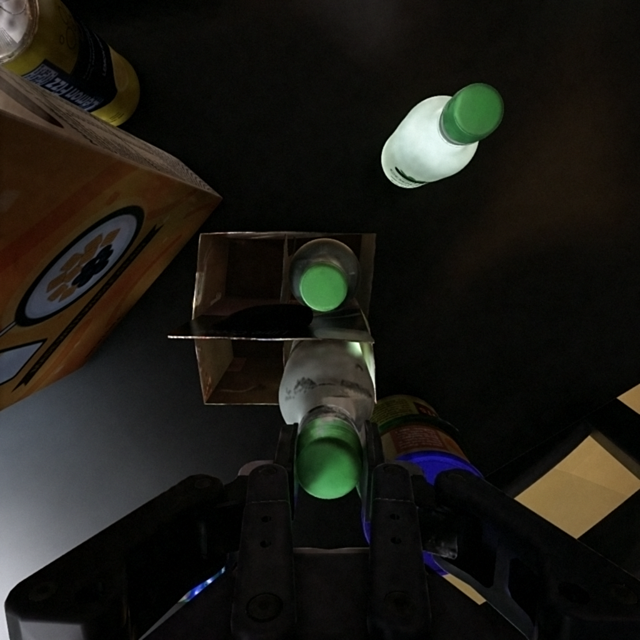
* **side shift to align with the white bottle at (419, 155) (m; use signs: + is right):** 0.057
* **fingers to the white bottle at (419, 155) forward along the approach axis (m):** 0.124
* **the white bottle at (419, 155) up/down from approach axis (gripper frame) (m; count down as positive):** -0.127
